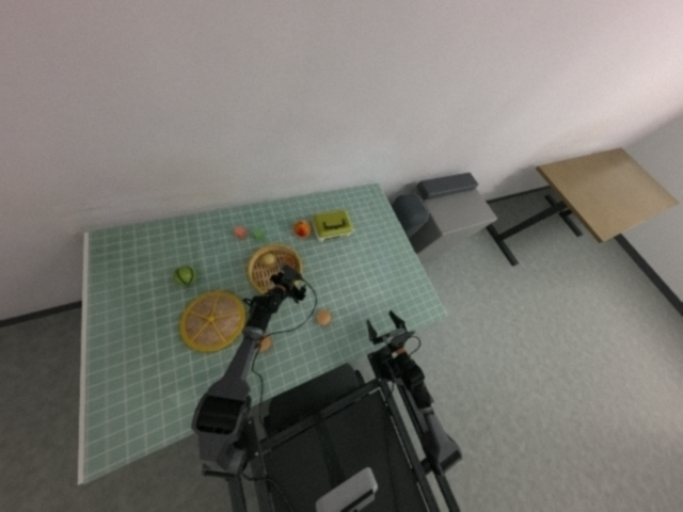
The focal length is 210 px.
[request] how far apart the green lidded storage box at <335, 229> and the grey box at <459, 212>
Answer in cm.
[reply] 93.2 cm
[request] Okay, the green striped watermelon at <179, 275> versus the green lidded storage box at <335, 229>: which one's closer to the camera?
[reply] the green striped watermelon
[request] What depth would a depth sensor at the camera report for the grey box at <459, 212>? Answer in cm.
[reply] 139.4 cm
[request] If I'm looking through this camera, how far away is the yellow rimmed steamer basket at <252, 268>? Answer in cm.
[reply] 89.8 cm
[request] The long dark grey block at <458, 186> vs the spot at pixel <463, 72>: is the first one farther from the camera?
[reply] yes
